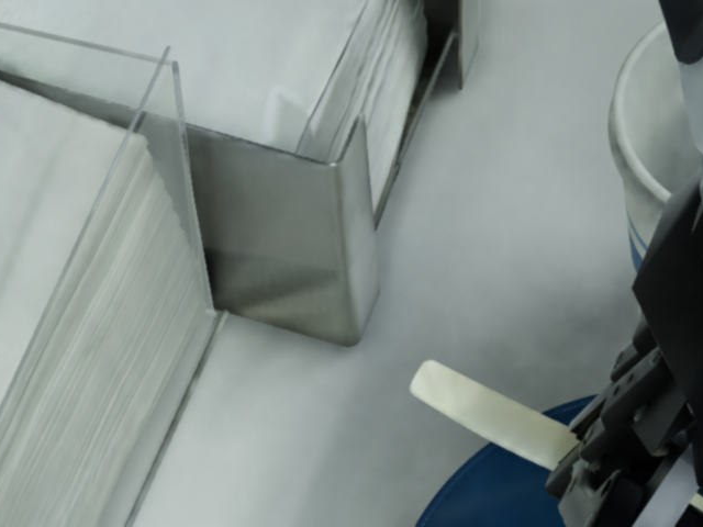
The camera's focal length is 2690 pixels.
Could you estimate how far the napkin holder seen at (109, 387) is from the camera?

0.836 metres

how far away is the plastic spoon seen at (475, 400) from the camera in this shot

0.768 metres

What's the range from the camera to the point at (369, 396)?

0.914 metres

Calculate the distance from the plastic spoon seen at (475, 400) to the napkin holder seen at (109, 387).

0.130 metres

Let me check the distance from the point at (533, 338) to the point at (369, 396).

0.060 metres

